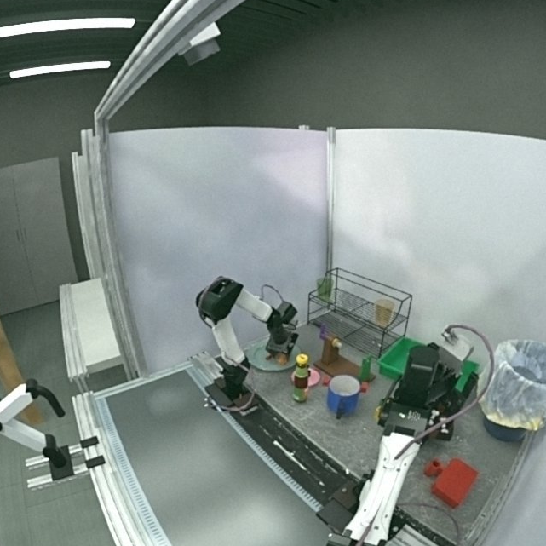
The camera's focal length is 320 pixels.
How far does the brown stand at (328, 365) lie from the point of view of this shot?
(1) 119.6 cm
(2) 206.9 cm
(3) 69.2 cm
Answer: 1
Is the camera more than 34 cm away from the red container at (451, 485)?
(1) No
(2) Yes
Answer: 2
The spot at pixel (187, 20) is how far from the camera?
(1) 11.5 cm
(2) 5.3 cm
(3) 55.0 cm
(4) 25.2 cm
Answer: 4
